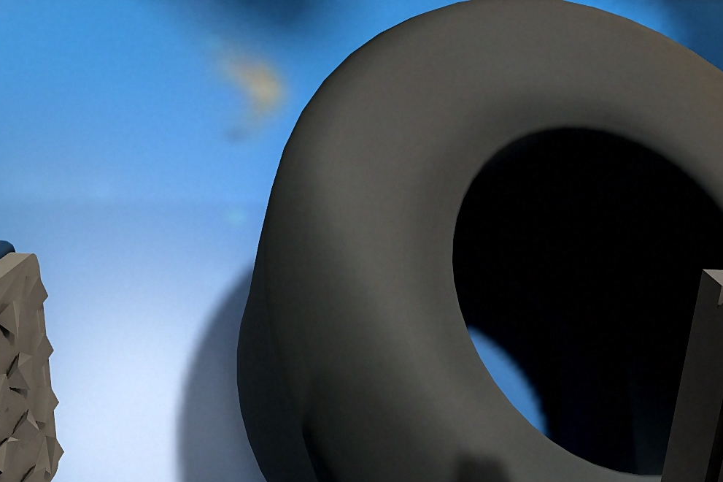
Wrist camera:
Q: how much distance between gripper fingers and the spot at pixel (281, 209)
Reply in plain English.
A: About 4.6 centimeters.
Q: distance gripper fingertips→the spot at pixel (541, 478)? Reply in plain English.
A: Close to 4.9 centimeters.
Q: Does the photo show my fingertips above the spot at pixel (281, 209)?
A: No.
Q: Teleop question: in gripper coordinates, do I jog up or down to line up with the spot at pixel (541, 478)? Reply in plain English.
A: It's down in the gripper's frame.
